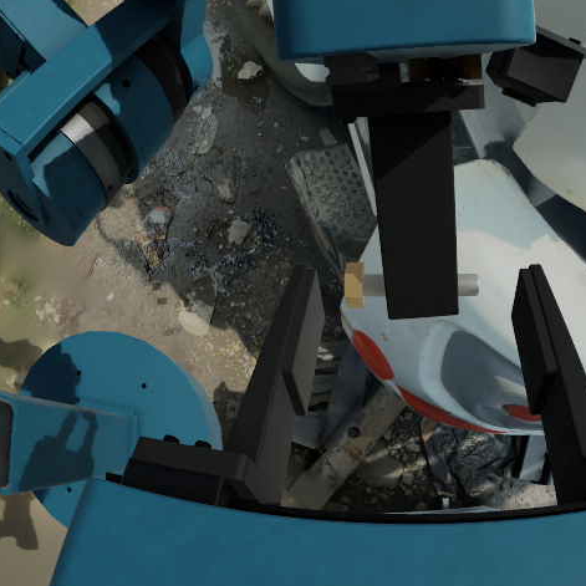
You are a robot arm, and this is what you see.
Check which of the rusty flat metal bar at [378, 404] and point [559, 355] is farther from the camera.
rusty flat metal bar at [378, 404]
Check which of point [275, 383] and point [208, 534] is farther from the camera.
point [275, 383]
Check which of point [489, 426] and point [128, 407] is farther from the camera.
point [128, 407]
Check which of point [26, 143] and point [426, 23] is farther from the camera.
point [26, 143]
